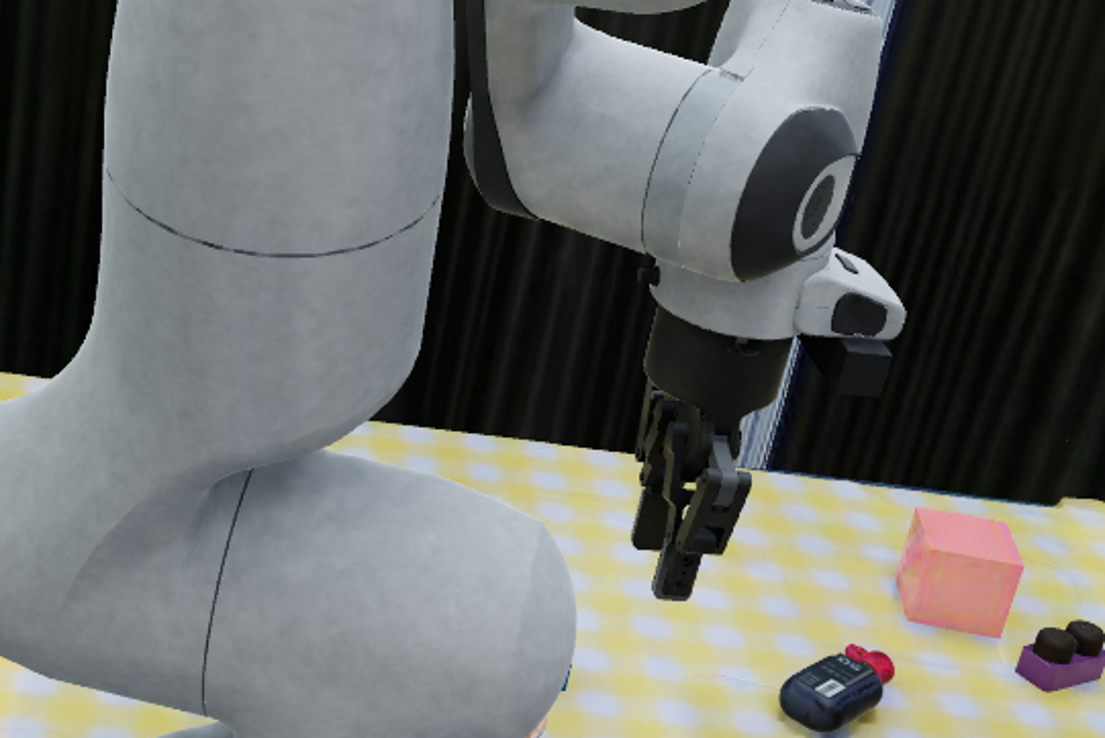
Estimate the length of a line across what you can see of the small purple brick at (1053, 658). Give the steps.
True span ≈ 6.4 cm
Edges: (1015, 668), (1102, 646)
Span in the image = √((1102 − 1015)² + (668 − 646)²) = 90 px
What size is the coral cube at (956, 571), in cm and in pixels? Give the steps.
True span ≈ 9.7 cm
Edges: (898, 560), (1018, 584)
Span in the image = √((1018 − 898)² + (584 − 560)²) = 122 px
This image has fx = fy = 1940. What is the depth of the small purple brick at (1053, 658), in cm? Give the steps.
Depth = focal length × true span ÷ span in the image = 1940 × 6.4 ÷ 90 = 138.0 cm
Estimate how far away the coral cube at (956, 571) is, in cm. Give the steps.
Depth = focal length × true span ÷ span in the image = 1940 × 9.7 ÷ 122 = 154.2 cm
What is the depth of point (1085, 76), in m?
1.800
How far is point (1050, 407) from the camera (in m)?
1.912
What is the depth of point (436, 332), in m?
2.006
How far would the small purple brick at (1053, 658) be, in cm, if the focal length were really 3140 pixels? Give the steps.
Depth = focal length × true span ÷ span in the image = 3140 × 6.4 ÷ 90 = 223.3 cm
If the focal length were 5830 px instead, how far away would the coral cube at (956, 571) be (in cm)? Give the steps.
Depth = focal length × true span ÷ span in the image = 5830 × 9.7 ÷ 122 = 463.5 cm
